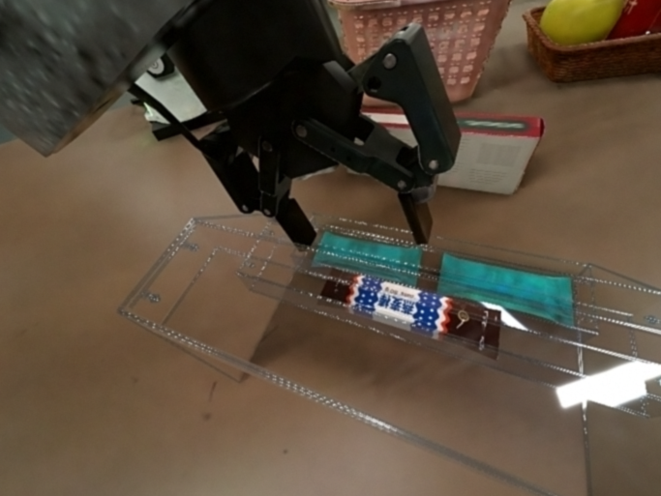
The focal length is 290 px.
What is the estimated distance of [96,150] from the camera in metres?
0.650

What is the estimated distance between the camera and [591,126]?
0.465 meters

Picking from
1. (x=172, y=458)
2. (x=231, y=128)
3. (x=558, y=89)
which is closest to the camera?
(x=231, y=128)

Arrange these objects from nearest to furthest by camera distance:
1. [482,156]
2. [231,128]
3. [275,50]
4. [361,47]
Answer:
[275,50] → [231,128] → [482,156] → [361,47]

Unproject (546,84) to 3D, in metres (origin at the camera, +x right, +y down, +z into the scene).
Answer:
(0.389, -0.297, 0.548)

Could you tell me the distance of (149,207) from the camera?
49.9cm

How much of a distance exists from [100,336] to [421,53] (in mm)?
450

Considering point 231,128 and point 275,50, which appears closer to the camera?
point 275,50

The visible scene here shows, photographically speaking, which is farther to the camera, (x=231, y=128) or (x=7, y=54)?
(x=231, y=128)

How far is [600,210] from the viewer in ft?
1.222

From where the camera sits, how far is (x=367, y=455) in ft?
0.831

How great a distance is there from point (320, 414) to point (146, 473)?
17.2cm

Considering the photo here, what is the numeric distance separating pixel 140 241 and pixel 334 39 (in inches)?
17.74

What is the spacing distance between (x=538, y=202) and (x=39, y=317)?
2.275 ft

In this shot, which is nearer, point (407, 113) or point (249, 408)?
point (407, 113)

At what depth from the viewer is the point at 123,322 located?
366 millimetres

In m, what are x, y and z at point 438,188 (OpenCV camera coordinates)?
(0.156, -0.088, 0.432)

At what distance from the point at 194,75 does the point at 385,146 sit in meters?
0.093

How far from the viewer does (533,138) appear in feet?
1.107

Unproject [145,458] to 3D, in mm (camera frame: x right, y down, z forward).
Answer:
(-179, 203, 272)

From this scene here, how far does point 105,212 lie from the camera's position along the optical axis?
0.508m

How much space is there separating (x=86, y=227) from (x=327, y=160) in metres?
0.538

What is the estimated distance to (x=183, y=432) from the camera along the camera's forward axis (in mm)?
281
